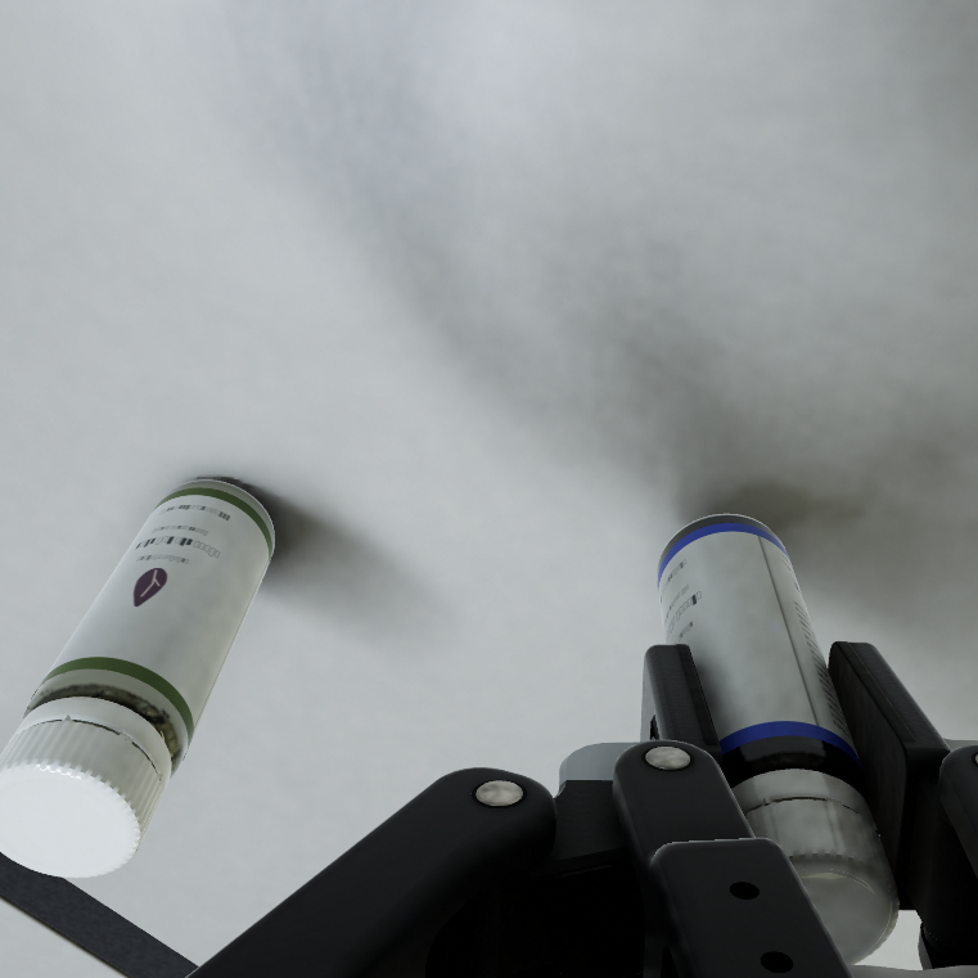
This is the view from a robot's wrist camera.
The displacement from the fingertips to the white bottle at (195, 600) in the end-effector frame is 90 mm left, 9 mm up and 22 mm forward.
